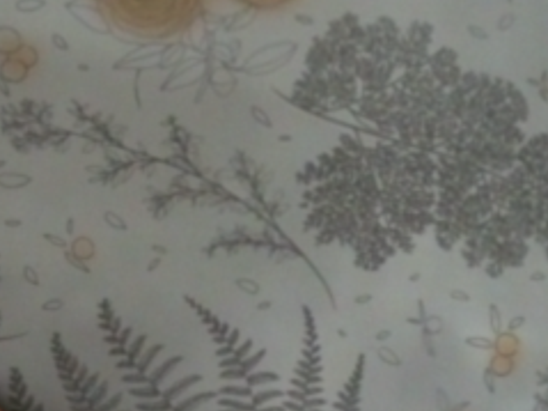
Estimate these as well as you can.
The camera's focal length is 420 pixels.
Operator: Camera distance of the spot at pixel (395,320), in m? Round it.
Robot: 0.17
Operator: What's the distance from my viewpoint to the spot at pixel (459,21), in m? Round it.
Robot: 0.20
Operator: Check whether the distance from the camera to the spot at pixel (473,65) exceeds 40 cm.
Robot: Nope
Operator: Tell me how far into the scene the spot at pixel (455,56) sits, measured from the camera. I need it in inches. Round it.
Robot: 8
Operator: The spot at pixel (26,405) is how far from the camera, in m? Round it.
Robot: 0.11
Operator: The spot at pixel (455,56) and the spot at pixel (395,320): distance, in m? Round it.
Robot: 0.10
